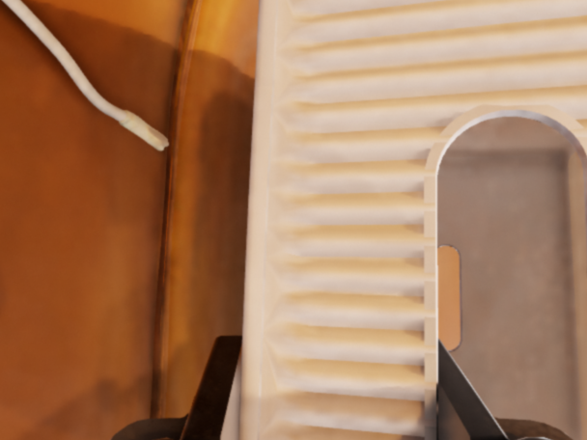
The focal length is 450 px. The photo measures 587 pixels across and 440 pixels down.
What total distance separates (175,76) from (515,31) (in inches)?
8.99

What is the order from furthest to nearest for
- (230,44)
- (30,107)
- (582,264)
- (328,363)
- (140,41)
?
(582,264) > (230,44) > (140,41) > (30,107) > (328,363)

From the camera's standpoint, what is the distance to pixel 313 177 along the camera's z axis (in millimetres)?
93

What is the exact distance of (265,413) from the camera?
0.089 m

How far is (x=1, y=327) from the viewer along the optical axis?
206 millimetres

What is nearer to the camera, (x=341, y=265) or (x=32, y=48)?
(x=341, y=265)

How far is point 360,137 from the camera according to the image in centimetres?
9.2

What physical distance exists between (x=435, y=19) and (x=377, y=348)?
0.217 feet

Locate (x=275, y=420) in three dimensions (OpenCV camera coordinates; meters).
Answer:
(-0.004, 0.039, 0.089)

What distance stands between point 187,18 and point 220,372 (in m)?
0.254

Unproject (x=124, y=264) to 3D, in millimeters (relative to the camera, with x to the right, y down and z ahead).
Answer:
(-89, 24, 237)

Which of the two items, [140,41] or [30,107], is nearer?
[30,107]

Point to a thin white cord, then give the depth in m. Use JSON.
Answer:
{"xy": [38, 28], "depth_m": 0.219}

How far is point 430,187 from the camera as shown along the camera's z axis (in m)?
0.087

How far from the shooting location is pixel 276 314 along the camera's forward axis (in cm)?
9.1

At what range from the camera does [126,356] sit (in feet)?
0.763

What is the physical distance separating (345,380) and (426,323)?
0.74 inches

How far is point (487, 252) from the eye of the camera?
0.425m
